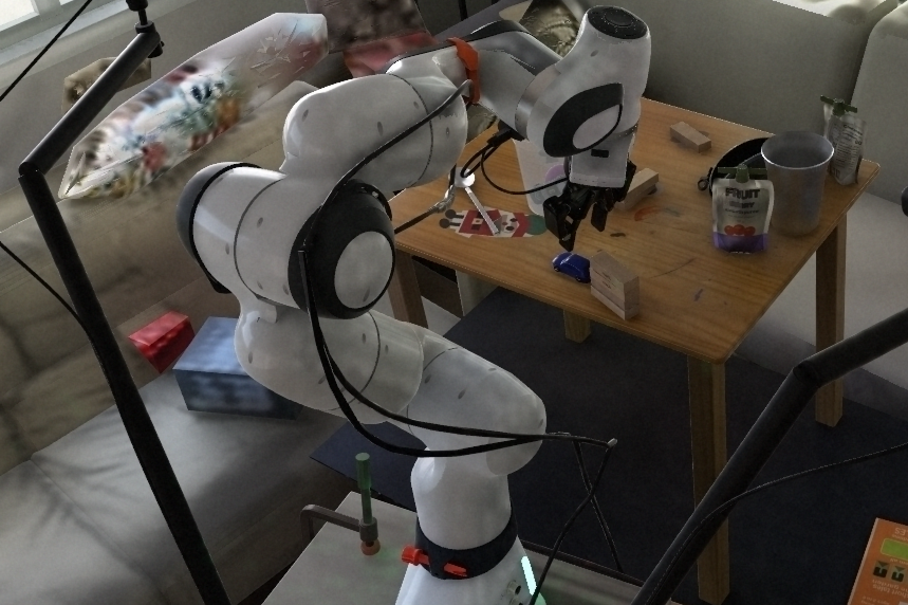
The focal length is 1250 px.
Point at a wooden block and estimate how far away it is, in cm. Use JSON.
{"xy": [614, 271], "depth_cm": 161.3}
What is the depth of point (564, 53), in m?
2.890
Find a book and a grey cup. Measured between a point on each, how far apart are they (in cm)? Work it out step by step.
Book: at (904, 572), depth ~ 191.9 cm
Grey cup: at (810, 157), depth ~ 172.8 cm
Difference across the image ~ 64.6 cm
Depth difference = 191.9 - 172.8 = 19.1 cm
Total distance = sqrt(difference across the image**2 + depth difference**2) = sqrt(64.6**2 + 19.1**2) = 67.4 cm
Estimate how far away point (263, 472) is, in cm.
230.5
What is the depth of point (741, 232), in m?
1.692
